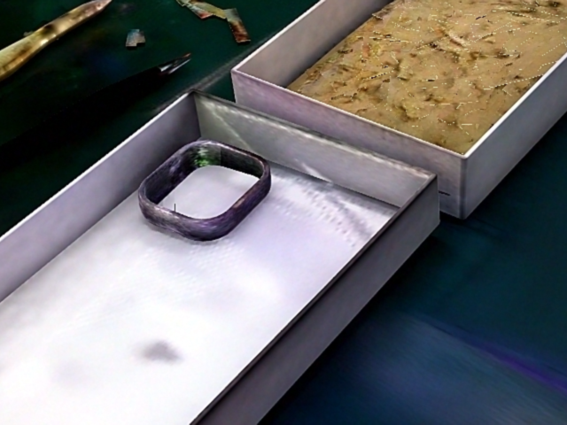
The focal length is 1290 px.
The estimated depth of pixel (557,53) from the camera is 562 mm.
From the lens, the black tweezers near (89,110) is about 560 mm away.
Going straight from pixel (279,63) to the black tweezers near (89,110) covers 85 mm.
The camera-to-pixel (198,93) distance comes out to 527 mm.
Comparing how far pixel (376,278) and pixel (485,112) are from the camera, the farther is pixel (485,112).
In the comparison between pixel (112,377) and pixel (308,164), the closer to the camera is pixel (112,377).
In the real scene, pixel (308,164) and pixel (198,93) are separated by 55 mm, point to point.
